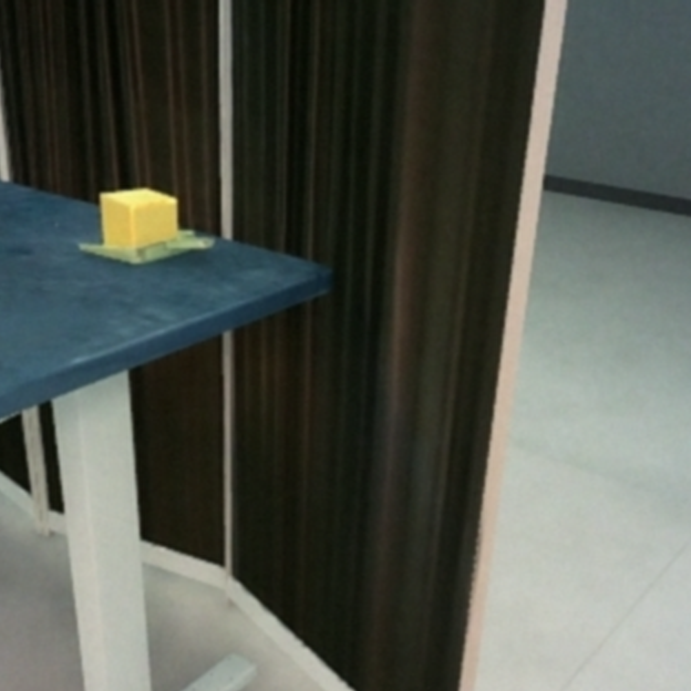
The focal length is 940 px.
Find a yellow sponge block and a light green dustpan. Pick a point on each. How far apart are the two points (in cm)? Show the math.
Yellow sponge block: at (131, 215), depth ≈ 117.6 cm
Light green dustpan: at (153, 251), depth ≈ 119.0 cm
Gap across the image ≈ 4.8 cm
Depth gap = 119.0 − 117.6 = 1.4 cm
Straight-line distance = √(gap across the image² + depth gap²) = √(4.8² + 1.4²) = 5.0 cm
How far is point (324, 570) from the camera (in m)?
1.443
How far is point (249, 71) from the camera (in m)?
1.271
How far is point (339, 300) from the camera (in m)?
1.236
